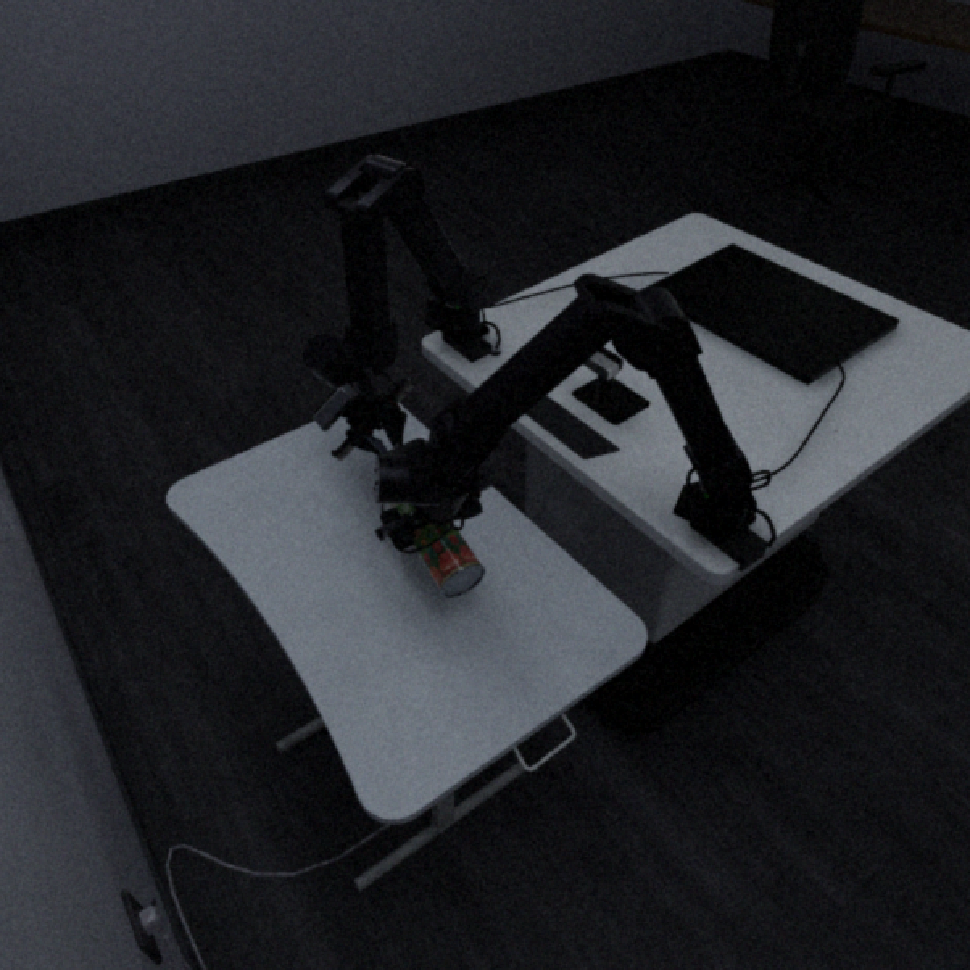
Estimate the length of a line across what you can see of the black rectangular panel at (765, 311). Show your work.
True span ≈ 38.0 cm
Opposite edges: (677, 271), (857, 353)
Apparent span = √((857 - 677)² + (353 - 271)²) = 198 px
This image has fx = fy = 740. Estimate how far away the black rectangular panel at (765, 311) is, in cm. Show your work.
Depth = focal length · true span / apparent span = 740 · 38.0 / 198 = 142.0 cm
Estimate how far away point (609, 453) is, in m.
1.178
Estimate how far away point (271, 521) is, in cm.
119.8
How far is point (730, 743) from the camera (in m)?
1.620
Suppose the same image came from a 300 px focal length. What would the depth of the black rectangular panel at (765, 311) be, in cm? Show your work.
Depth = focal length · true span / apparent span = 300 · 38.0 / 198 = 57.6 cm
